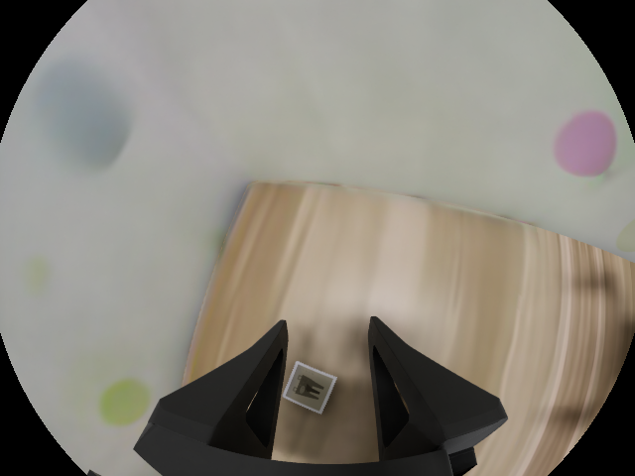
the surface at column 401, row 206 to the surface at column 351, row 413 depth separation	4.6 centimetres
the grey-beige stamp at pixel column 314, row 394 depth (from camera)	12.4 centimetres
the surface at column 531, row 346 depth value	9.5 centimetres
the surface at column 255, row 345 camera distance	7.8 centimetres
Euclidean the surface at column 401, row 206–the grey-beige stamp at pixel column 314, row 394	14.5 centimetres
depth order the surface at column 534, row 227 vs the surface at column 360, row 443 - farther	the surface at column 534, row 227
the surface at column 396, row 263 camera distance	14.7 centimetres
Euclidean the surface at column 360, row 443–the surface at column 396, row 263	12.7 centimetres
